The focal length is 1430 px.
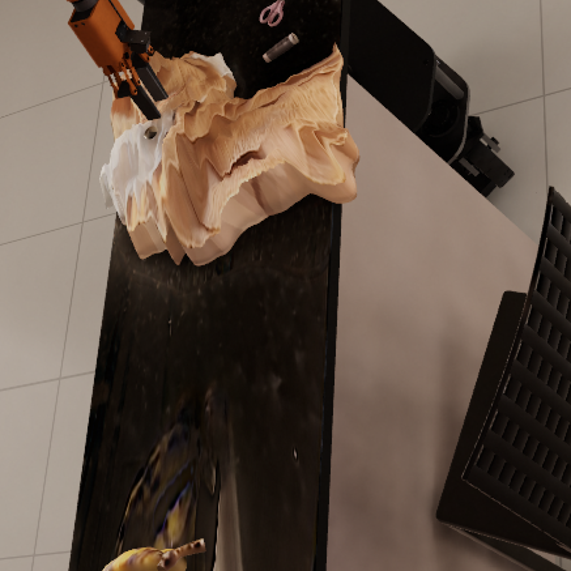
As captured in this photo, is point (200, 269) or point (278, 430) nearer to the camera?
point (278, 430)

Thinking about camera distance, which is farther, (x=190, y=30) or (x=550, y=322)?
(x=190, y=30)

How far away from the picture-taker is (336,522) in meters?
2.123

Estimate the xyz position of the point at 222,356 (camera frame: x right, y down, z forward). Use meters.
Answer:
(-0.083, 0.092, 1.906)

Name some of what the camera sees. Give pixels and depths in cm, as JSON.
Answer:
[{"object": "beige fabric garment", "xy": [188, 199], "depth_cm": 199.9}, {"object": "black chair", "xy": [546, 361], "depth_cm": 190.7}]

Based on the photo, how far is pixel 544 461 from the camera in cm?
196.2

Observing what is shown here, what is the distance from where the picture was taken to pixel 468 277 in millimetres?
2658

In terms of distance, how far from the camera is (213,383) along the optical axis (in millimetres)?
1897

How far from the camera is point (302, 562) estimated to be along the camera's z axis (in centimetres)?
171.4

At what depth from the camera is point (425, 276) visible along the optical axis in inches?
98.94

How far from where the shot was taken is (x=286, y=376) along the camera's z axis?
1831mm

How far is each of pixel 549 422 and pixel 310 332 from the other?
1.166 feet

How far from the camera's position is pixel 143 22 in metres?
2.276

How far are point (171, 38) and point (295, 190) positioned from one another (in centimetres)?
43.9

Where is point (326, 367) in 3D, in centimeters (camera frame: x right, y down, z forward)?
(5.0, 10.1, 180.3)

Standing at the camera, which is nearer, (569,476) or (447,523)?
(569,476)

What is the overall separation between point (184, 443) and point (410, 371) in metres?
0.620

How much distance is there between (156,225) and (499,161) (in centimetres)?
115.8
